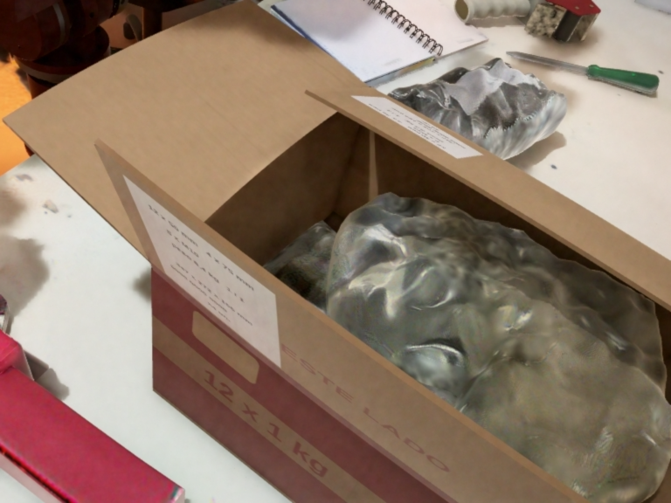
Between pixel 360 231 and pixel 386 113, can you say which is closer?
pixel 386 113

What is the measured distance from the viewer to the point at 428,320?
0.465 metres

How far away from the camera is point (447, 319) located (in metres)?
0.457

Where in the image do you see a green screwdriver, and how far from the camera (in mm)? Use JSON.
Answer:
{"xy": [629, 79], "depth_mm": 970}

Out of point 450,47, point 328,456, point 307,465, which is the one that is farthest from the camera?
point 450,47

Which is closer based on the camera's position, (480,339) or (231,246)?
(231,246)

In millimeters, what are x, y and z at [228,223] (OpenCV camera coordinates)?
(-79, -21, 467)

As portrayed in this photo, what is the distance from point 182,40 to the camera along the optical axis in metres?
0.511

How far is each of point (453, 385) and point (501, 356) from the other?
0.042 meters

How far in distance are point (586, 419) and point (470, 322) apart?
0.324ft

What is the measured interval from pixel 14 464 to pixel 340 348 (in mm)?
281

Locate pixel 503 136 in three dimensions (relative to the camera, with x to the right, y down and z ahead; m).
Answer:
(0.193, -0.132, 0.728)

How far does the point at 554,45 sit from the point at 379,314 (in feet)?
2.432

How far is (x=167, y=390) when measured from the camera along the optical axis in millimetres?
501

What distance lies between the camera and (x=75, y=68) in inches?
32.61

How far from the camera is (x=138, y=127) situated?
44.8cm

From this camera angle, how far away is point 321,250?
22.56 inches

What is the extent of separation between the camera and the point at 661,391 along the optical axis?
458mm
